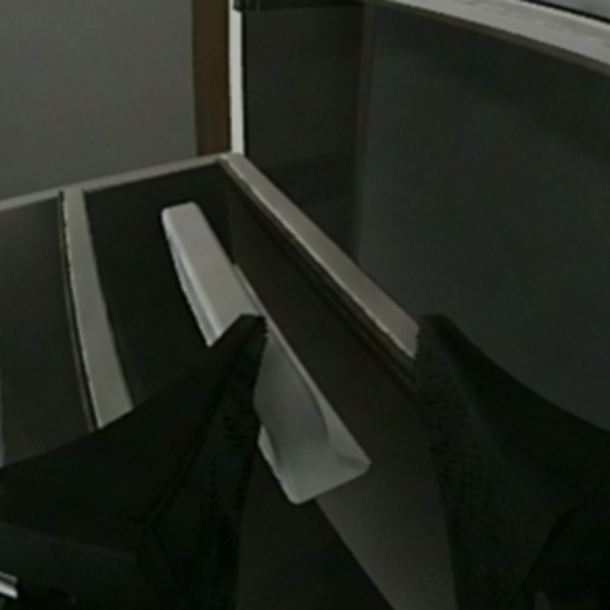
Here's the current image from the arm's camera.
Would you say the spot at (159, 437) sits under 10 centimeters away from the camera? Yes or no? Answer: yes
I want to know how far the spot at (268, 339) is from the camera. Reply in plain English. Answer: Looks like 11.2 centimeters.
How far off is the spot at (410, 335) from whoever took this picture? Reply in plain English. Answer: Roughly 15.6 centimeters from the viewpoint.
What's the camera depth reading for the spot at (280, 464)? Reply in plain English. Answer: The depth is 10.4 centimeters.
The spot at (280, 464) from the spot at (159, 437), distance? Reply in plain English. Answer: ~4.7 centimeters
